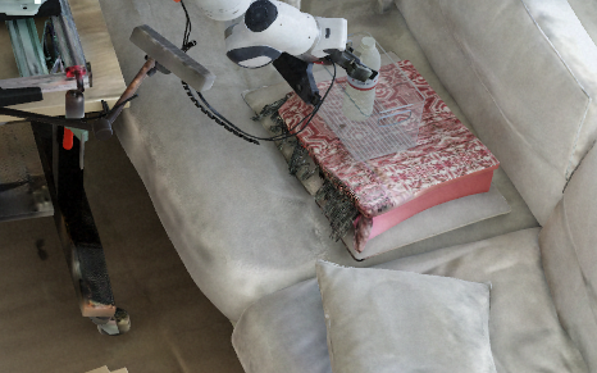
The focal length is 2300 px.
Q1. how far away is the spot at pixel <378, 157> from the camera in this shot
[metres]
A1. 4.76 m

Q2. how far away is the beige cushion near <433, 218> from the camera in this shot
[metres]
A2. 4.75 m

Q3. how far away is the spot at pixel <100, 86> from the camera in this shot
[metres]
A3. 4.49 m

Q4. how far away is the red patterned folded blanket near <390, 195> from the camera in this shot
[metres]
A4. 4.66 m

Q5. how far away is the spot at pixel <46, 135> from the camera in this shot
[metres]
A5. 5.20 m

